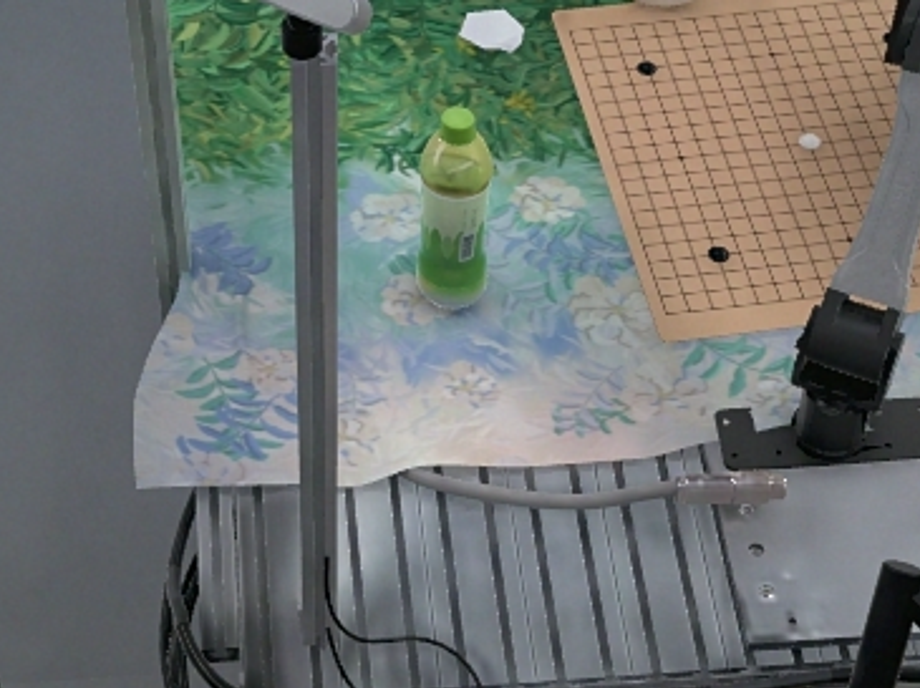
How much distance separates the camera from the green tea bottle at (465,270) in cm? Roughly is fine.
206
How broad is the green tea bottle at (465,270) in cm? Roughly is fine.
6
